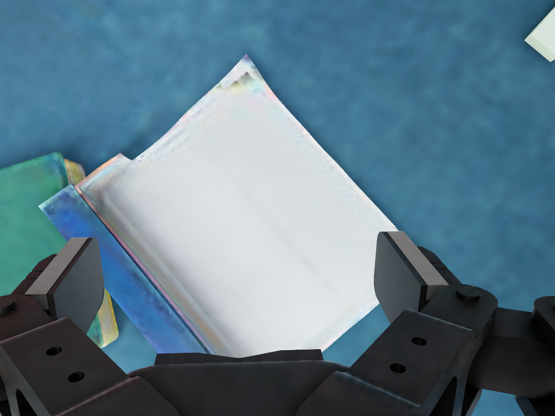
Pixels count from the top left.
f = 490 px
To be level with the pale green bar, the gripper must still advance 134 millimetres.
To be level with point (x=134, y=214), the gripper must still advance 126 millimetres.
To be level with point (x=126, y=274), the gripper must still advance 85 millimetres.
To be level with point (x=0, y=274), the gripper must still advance 96 millimetres.
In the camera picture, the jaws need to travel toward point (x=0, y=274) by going down.
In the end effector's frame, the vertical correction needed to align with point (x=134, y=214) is 31 millimetres down.
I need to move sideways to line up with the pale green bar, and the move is 172 millimetres to the right.
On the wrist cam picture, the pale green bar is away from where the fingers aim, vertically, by 72 millimetres up.
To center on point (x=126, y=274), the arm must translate left.
